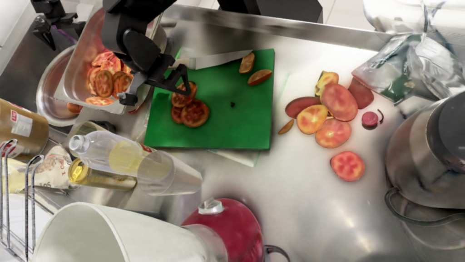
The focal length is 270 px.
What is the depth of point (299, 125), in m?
0.57
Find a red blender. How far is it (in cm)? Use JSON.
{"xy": [238, 230], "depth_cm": 45.9}
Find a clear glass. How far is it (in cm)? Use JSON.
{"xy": [155, 179], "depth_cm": 55.7}
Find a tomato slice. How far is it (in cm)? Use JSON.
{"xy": [334, 134], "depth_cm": 54.5}
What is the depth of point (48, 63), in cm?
116.8
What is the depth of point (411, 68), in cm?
48.5
